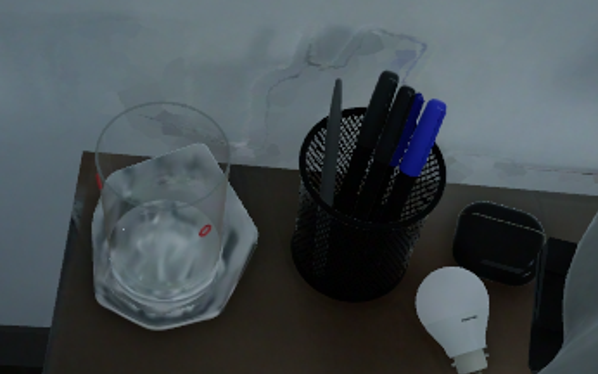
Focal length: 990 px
[request] Along the viewing direction, how far away is the clear container near (171,243)? Use inches. Roughly is fine. Return JSON.
[reply] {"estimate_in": 21}
[request] Depth estimate for the surface at (451,348), please. Use inches. Roughly is fine. Return JSON.
[reply] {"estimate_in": 24}
[request] How far is it from the black mesh pen holder near (381,286) over to the clear container near (171,243)? Use inches. Roughly is fine. Return JSON.
[reply] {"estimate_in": 6}
[request] From where this photo was taken, how far away is the black mesh pen holder near (381,286)? Use inches. Roughly is fine. Return JSON.
[reply] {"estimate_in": 25}
[request] Straight-line distance, the surface at (465,264) to the white light bulb near (462,312)? Use inches. Roughly is fine. Return JSON.
[reply] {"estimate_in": 2}
